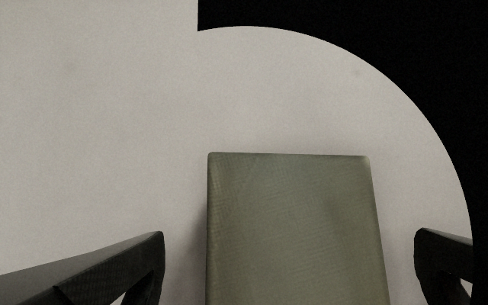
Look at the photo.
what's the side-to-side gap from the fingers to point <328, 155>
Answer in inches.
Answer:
0.5 in right
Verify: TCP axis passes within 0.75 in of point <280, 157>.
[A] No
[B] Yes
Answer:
A
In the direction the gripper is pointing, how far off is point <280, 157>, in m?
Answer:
0.006 m
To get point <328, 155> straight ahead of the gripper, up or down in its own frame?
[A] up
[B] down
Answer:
A
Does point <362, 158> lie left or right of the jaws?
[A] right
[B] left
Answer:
A
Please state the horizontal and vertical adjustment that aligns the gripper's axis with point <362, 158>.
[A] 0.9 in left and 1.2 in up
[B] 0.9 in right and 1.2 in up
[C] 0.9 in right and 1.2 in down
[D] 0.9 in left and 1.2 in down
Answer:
B
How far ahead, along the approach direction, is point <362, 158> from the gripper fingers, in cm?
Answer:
0.6 cm
